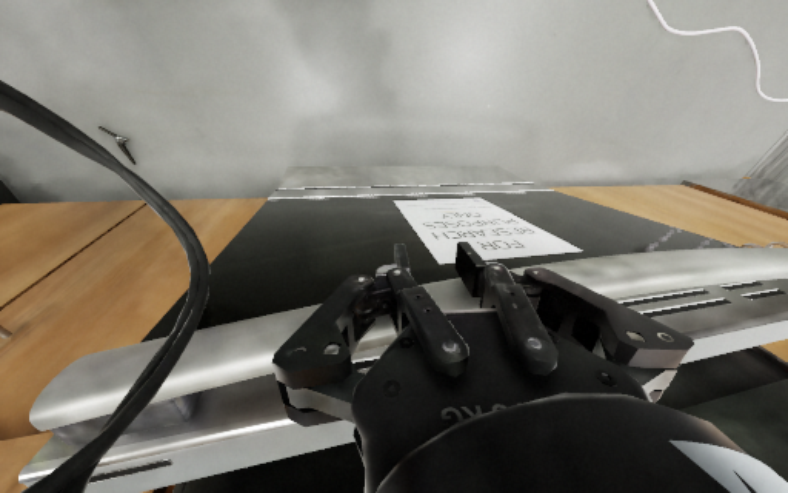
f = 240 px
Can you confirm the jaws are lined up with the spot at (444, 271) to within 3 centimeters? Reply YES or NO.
NO
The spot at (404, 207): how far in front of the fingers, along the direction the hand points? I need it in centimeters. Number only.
33.0
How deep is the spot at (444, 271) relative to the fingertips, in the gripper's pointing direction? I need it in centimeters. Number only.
8.7
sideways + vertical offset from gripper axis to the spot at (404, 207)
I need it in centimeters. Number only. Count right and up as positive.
[1.0, -4.4]
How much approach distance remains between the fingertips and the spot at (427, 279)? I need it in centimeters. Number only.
7.1
